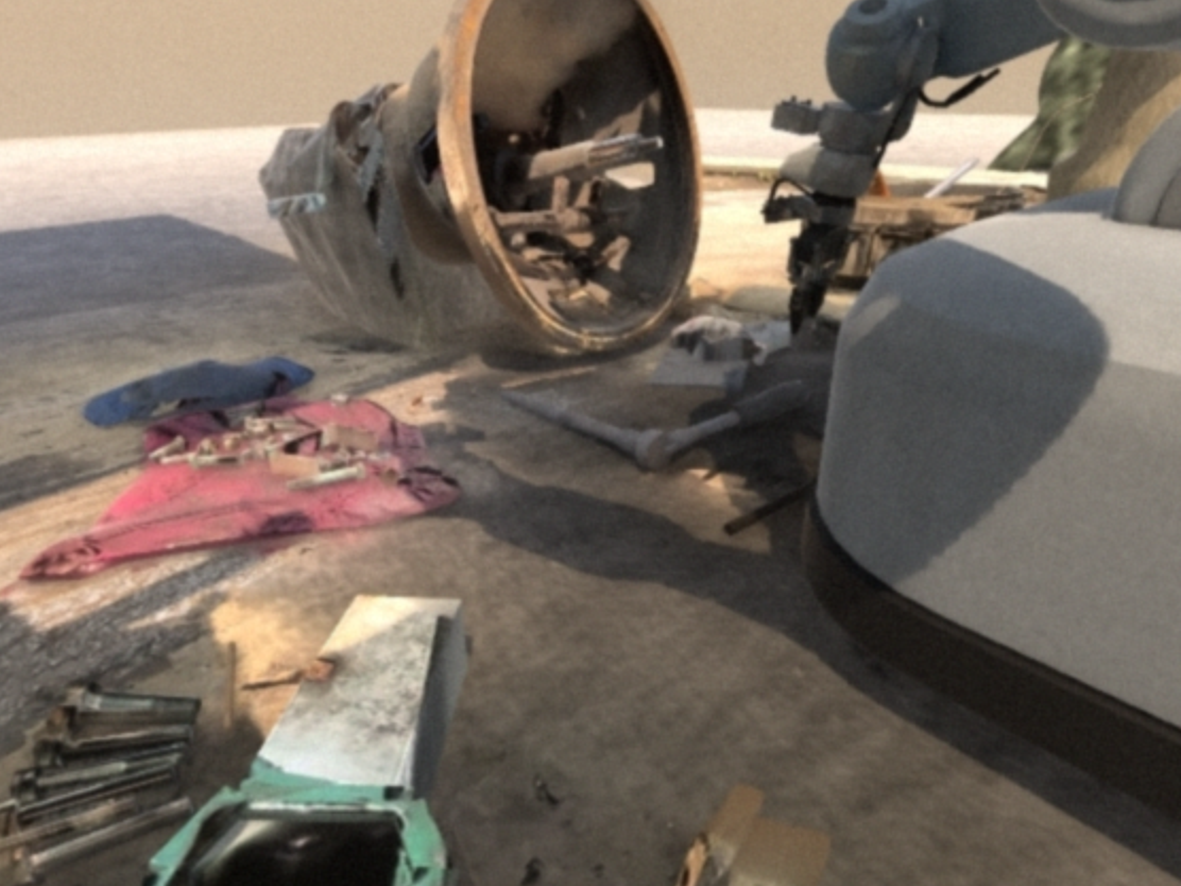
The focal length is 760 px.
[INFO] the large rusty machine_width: 44.7 centimetres
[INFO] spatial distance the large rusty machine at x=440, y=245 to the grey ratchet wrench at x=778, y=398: 53.3 centimetres
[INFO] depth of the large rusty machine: 107.6 centimetres
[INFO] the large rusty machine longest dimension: 62.9 centimetres
